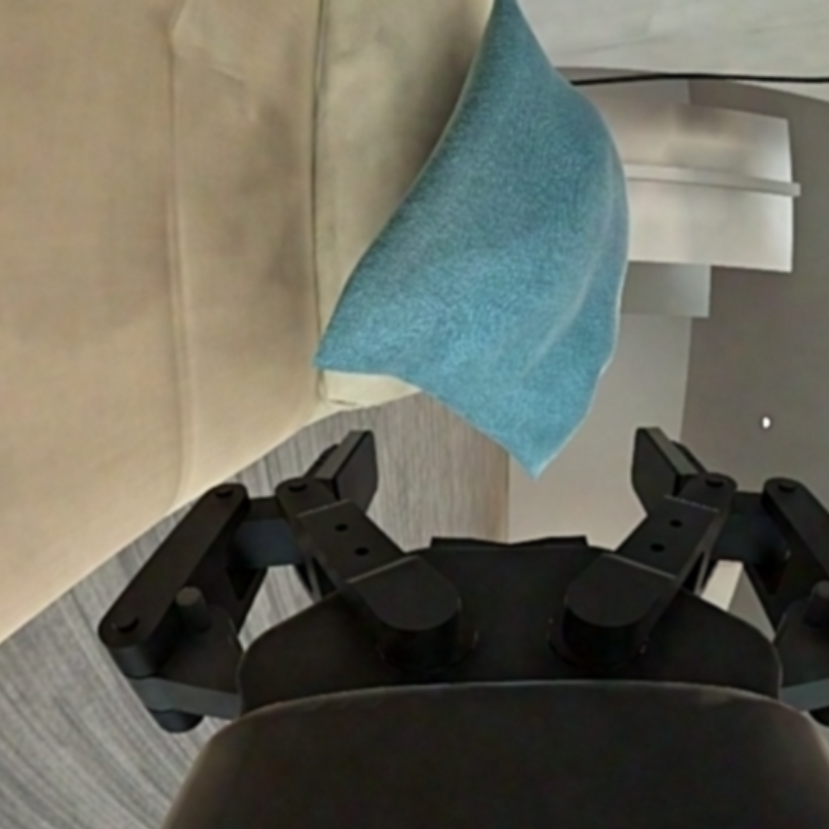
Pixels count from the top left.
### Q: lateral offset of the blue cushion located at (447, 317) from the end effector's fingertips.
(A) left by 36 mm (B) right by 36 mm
A

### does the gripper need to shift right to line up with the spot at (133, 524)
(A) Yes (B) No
B

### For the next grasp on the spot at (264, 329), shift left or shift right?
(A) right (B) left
B

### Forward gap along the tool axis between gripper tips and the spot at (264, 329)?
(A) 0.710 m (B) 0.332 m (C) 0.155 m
C

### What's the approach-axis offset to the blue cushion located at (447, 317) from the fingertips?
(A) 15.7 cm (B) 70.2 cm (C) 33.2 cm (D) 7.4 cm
A

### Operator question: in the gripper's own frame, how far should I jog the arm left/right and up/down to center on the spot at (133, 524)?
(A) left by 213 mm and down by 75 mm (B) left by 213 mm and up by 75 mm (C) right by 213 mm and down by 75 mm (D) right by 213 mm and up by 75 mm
A

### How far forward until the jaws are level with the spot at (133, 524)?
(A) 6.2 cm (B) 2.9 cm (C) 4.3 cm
B

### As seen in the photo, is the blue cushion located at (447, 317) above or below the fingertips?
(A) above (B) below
A

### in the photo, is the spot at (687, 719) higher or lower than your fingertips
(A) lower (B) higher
A

